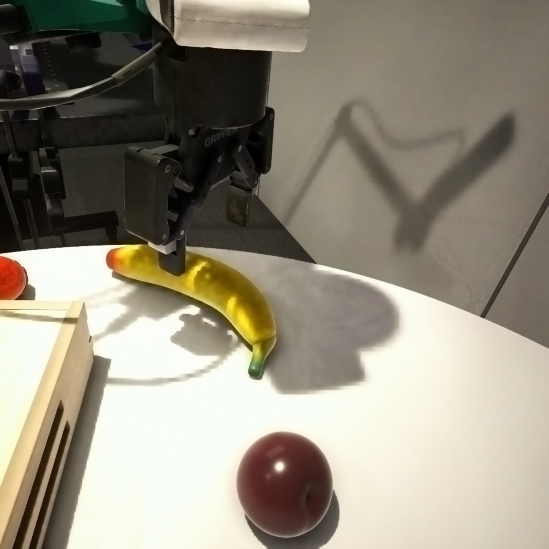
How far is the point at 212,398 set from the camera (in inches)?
12.27

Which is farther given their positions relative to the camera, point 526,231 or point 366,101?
point 366,101

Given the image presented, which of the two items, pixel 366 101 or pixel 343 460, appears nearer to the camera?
pixel 343 460

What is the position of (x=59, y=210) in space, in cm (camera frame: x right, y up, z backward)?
(-23.1, 6.8, -46.9)

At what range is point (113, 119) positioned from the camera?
53.5 centimetres

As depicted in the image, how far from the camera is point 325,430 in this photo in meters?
0.302

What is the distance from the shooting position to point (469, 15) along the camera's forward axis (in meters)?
0.923

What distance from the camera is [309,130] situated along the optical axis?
1.558m

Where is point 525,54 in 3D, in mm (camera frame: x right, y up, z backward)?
(481, 422, -837)

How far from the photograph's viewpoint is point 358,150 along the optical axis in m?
1.339

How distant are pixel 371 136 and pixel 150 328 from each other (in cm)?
108.9

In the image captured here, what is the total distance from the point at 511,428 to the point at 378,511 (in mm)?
129

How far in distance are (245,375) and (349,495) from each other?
11.0 centimetres

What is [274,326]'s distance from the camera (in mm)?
343

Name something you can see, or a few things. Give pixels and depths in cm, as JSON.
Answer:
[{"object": "toy plum", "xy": [282, 470], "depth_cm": 22.7}, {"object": "yellow toy banana", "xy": [215, 282], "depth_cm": 35.8}]

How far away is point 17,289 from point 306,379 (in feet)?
0.787

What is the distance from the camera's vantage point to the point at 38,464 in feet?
0.722

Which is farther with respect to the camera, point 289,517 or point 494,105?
point 494,105
